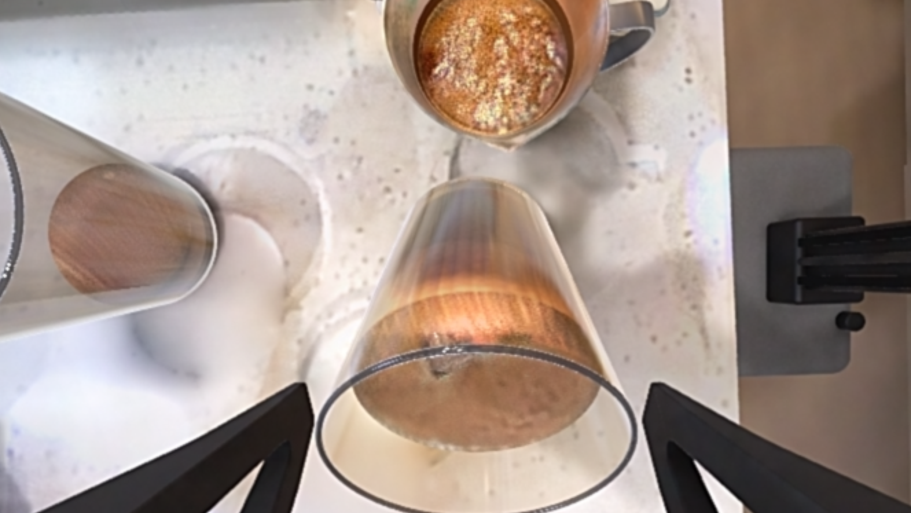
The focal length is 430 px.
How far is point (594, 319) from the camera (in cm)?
19.8
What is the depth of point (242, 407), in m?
0.20
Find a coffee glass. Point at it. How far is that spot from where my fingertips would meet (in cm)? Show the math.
Where the fingertips would meet: pixel (478, 403), depth ≈ 11.4 cm
Coffee glass: pixel (525, 407), depth ≈ 12.8 cm
Forward = object depth − fingertip depth = 12.8 − 11.4 = 1.4 cm
Right of the fingertips ≈ 1.4 cm
Down from the fingertips ≈ 0.6 cm
Distance = √(forward² + right² + down²) = √(1.4² + 1.4² + 0.6²) = 2.1 cm
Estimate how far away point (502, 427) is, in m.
0.14
